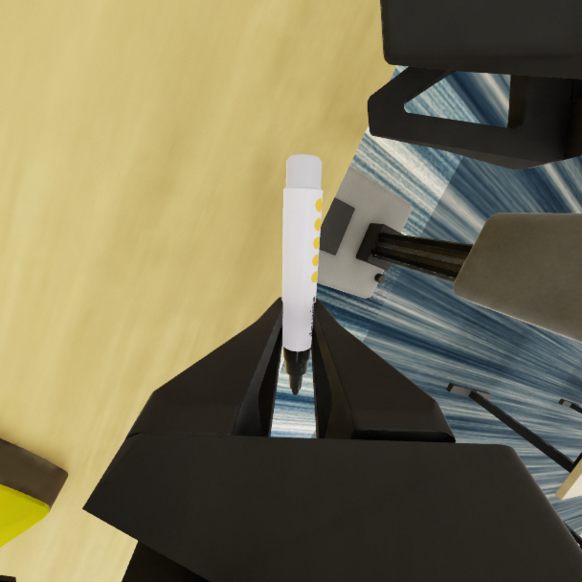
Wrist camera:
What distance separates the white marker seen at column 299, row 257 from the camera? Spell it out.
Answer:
Ninety-three millimetres
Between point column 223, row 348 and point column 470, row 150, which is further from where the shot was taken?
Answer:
Point column 470, row 150
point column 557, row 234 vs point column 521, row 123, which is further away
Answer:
Point column 557, row 234
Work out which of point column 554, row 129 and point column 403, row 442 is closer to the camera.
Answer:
Point column 403, row 442
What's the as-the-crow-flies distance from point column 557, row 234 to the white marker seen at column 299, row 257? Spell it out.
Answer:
Four hundred thirty-six millimetres
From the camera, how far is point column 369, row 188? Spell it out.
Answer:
Eight hundred twenty-six millimetres
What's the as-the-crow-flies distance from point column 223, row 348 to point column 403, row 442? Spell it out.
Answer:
Forty-seven millimetres
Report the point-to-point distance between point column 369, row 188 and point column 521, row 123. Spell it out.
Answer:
Eight hundred forty-five millimetres
